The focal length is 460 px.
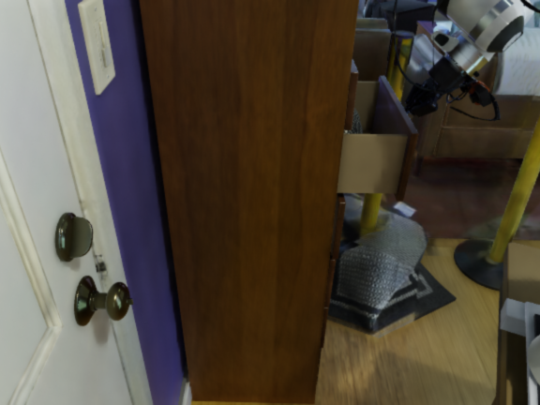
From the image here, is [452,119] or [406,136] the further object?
[452,119]

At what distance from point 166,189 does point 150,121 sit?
0.15 metres

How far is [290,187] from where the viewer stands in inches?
40.50

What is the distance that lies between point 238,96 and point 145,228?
1.100 feet

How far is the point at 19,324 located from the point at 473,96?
99.5 centimetres

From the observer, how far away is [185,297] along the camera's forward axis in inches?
48.50

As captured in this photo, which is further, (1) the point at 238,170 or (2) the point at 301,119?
(1) the point at 238,170

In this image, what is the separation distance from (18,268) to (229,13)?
55.3 cm

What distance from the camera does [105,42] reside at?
67.5 cm

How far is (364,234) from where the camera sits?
214.9 cm

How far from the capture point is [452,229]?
2.27 m

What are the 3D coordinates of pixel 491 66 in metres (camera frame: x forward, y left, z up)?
(2.261, -1.087, 0.669)

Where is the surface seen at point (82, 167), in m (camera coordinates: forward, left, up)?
(0.622, 0.250, 0.047)

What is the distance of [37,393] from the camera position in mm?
528

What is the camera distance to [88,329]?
0.68 metres

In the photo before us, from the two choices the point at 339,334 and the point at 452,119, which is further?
the point at 452,119

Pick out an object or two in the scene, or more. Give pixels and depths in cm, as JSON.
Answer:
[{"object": "wooden cabinet", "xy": [235, 281], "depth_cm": 119.6}, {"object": "cabinet top drawer", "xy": [353, 72], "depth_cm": 88.8}, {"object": "light switch", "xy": [94, 24], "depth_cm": 64.4}, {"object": "barrier post", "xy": [481, 251], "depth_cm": 208.5}]

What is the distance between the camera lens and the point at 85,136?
0.61 metres
